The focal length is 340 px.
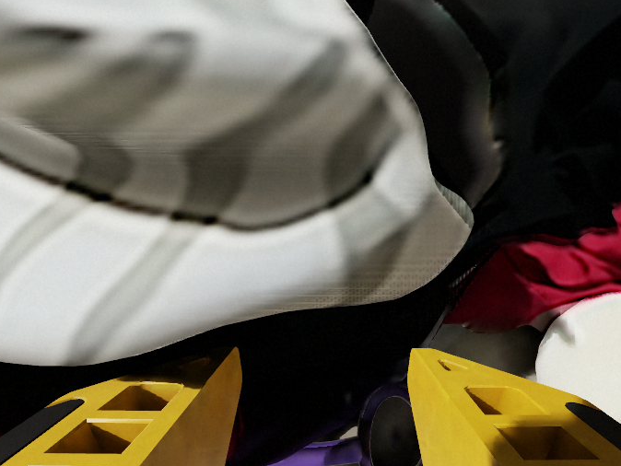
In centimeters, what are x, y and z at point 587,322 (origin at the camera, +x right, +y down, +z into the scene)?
(11.4, 3.7, 13.4)

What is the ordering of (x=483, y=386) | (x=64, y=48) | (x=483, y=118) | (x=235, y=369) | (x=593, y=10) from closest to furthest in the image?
(x=64, y=48) → (x=483, y=386) → (x=235, y=369) → (x=483, y=118) → (x=593, y=10)

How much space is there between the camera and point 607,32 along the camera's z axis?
0.130 m

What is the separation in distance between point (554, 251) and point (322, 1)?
15.0cm

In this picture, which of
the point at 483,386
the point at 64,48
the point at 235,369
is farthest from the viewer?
the point at 235,369

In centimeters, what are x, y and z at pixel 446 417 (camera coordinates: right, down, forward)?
(2.7, 3.6, 6.4)

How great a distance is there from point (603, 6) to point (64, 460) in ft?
0.695

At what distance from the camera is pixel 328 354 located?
122 millimetres

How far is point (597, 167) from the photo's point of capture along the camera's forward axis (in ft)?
0.451

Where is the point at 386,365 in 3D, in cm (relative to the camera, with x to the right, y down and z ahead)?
(3.2, 5.5, 13.9)

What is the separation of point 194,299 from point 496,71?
11.5 cm

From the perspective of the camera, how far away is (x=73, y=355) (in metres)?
0.049

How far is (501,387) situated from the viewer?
6.6cm

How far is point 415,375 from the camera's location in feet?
0.280

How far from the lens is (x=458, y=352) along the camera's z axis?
0.153m

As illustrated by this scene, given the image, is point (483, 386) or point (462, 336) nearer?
point (483, 386)

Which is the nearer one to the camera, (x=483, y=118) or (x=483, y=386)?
(x=483, y=386)

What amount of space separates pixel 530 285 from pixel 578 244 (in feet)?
0.086

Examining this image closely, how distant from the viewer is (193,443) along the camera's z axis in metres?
0.065

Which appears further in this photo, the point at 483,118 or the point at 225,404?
the point at 483,118

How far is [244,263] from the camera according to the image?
0.176 ft

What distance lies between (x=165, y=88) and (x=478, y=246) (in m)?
0.129

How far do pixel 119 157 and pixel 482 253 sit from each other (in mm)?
136
